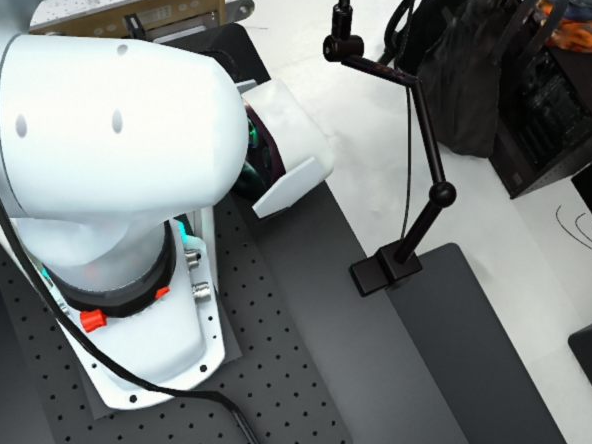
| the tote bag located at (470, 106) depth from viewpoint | 1.45 m. |
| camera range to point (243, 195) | 0.74 m. |
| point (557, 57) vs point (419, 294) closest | Point (419, 294). |
